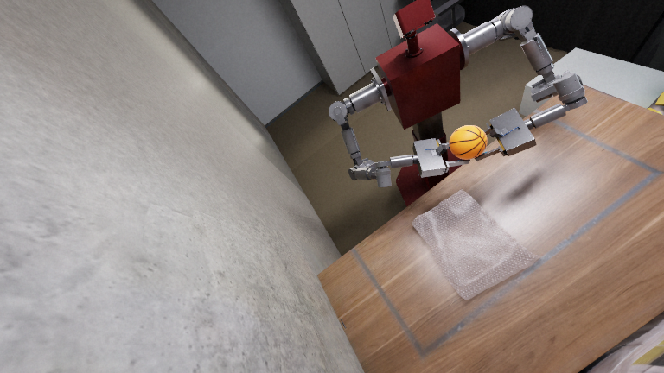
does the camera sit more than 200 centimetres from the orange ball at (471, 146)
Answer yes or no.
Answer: no
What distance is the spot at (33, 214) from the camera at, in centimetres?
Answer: About 35.1 centimetres from the camera.
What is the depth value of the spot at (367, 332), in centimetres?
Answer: 104.9 centimetres, roughly.
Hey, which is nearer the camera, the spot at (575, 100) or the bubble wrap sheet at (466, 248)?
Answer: I'd say the spot at (575, 100).
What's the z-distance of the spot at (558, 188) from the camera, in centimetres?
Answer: The spot at (558, 188) sits about 101.2 centimetres away.
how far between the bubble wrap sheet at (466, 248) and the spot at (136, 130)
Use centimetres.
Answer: 119.6 centimetres or so.
